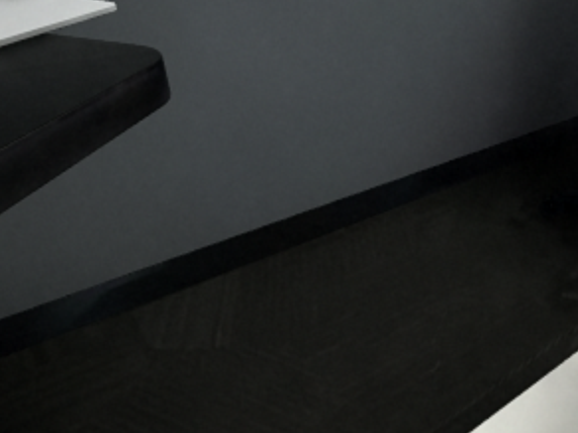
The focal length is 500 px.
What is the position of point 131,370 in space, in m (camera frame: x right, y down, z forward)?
(-0.348, 0.366, 1.153)

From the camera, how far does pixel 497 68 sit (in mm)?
1588

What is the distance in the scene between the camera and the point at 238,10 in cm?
113.5

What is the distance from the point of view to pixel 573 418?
8.72 inches

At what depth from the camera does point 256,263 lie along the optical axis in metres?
1.45

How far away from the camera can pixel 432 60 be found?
1.45 metres

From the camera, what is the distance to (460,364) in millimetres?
1085

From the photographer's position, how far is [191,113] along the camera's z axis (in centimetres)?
118.3

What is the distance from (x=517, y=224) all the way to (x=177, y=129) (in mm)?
1050

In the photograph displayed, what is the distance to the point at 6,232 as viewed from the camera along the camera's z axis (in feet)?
3.64

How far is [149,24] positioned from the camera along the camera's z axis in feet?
3.50

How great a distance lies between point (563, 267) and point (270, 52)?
38.24 inches

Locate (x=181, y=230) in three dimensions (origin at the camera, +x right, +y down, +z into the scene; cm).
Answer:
(-25.3, 5.3, 130.3)

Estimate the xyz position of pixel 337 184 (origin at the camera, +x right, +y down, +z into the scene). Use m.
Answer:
(0.157, -0.073, 1.486)

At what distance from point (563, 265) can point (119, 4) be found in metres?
1.25
